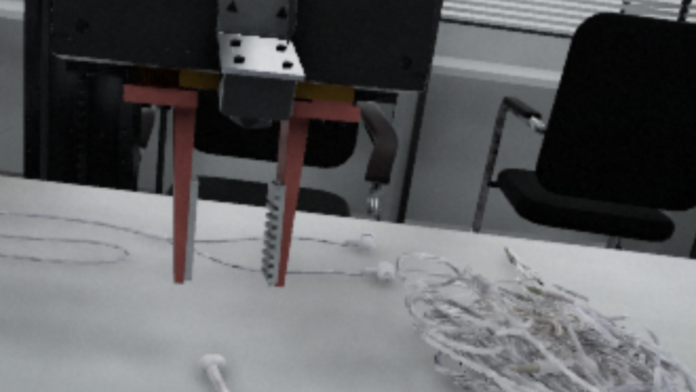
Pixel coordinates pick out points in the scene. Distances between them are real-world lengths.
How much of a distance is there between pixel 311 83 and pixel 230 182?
53.63 inches

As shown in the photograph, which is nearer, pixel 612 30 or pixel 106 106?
pixel 106 106

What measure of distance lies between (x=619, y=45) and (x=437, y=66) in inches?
27.26

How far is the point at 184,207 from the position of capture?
260mm

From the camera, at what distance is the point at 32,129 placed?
2.738 ft

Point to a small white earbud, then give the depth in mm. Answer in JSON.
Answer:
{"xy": [209, 365], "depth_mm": 285}

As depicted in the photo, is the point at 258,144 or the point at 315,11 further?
the point at 258,144

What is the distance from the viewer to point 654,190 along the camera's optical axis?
1.72 m

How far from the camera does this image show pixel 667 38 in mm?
1561

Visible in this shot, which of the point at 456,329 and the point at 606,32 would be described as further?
the point at 606,32

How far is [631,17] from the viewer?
61.06 inches

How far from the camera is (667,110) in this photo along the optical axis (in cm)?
163.3

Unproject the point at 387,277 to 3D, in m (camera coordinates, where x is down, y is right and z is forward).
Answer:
(0.050, 0.023, 0.413)

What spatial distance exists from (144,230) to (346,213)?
1.07 meters

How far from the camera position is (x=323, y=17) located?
0.829 feet

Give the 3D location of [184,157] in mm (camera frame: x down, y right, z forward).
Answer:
(-15, -63, 258)

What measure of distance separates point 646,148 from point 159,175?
48.58 inches

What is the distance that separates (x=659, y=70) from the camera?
1593 mm
